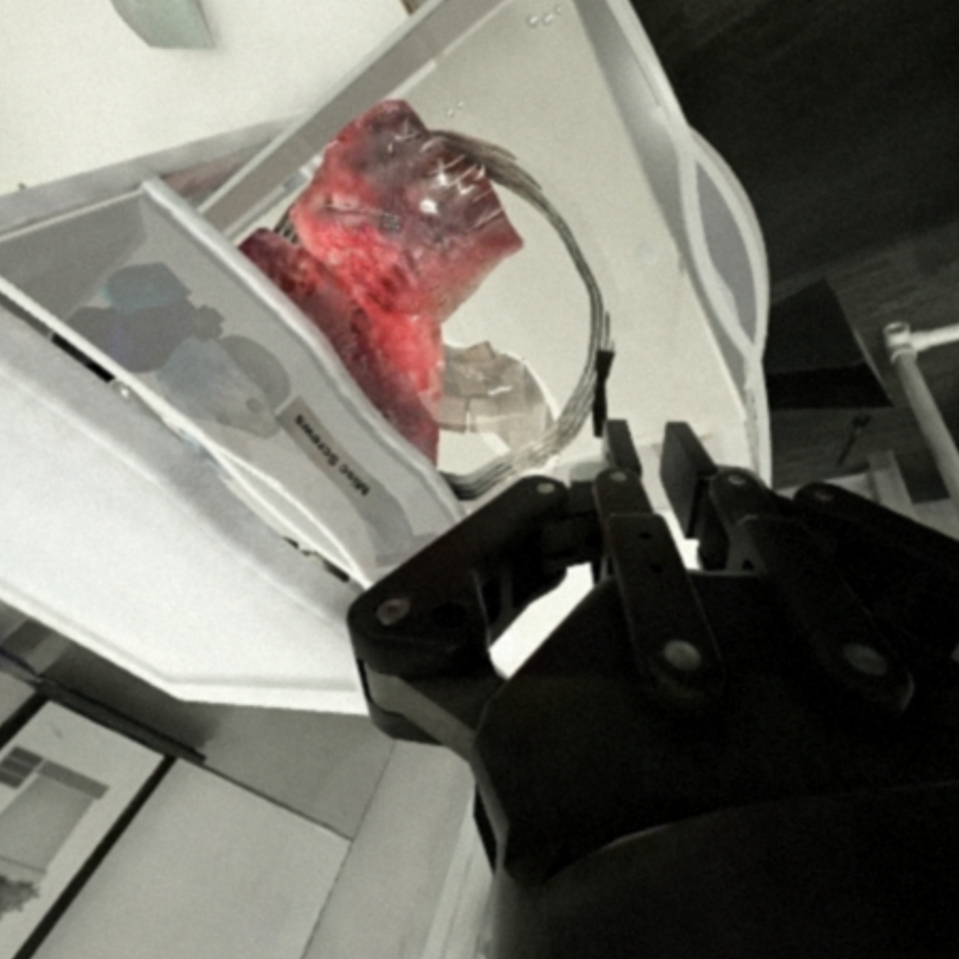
From the wrist cam's viewpoint, getting the tool on pixel (237, 77) means going up.
Pixel (237, 77) lies ahead of the gripper tips, along the gripper axis, by 10.9 centimetres.
Measured at the fingertips, my distance to pixel (18, 163) is 37.3 centimetres.
Relative to the jaws, the side-to-side position of pixel (237, 77) is 16.8 centimetres left.
